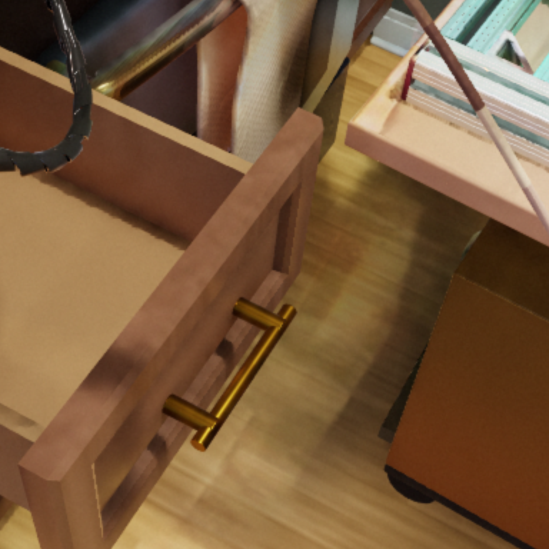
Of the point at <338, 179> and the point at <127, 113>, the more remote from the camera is the point at <338, 179>.
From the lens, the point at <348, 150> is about 1812 mm away.
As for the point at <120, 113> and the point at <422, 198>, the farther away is the point at <422, 198>.
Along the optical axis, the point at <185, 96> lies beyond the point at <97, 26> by 184 mm.
